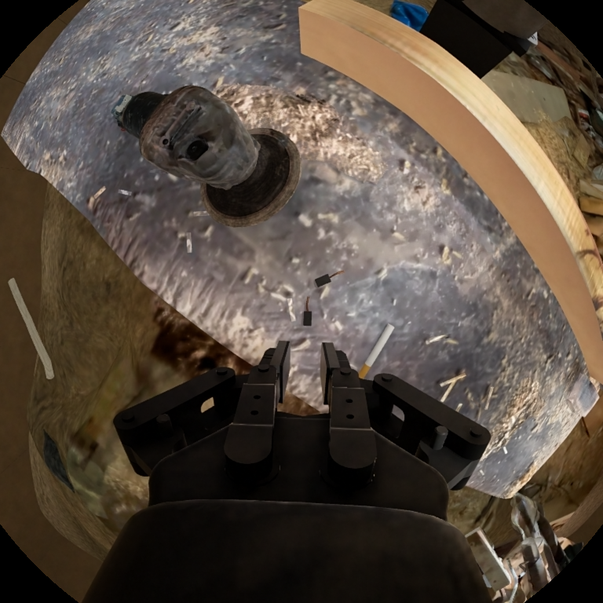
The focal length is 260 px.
[INFO] the grinder at (201, 138) range from camera: 15 centimeters.
[INFO] depth of pixel (316, 31): 14 centimeters.
[INFO] the long yellow wooden plank at (505, 158) depth value: 15 centimeters.
[INFO] pixel (190, 402) range from camera: 9 centimeters.
